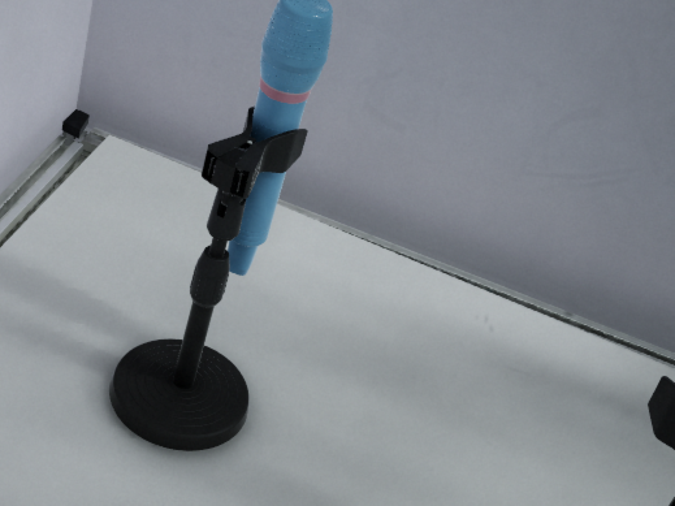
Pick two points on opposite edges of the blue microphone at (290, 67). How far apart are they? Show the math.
True span ≈ 4.2 cm
Edge pixels: (260, 62), (321, 72)
Span in pixels = √((321 - 260)² + (72 - 62)²) = 62 px
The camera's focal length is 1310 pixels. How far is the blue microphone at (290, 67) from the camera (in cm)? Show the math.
Depth = focal length × true span / span in pixels = 1310 × 4.2 / 62 = 88.7 cm
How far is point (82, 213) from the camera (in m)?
1.201
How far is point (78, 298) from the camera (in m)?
1.109
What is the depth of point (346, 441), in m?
1.044
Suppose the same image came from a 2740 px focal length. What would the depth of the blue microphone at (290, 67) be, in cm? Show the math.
Depth = focal length × true span / span in pixels = 2740 × 4.2 / 62 = 185.6 cm
